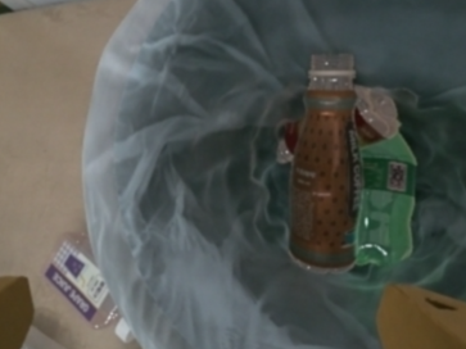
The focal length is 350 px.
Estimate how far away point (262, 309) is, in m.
0.187
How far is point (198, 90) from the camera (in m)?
0.225
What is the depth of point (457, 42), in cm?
21.7
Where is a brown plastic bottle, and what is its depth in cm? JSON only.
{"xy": [325, 203], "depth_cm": 26.6}
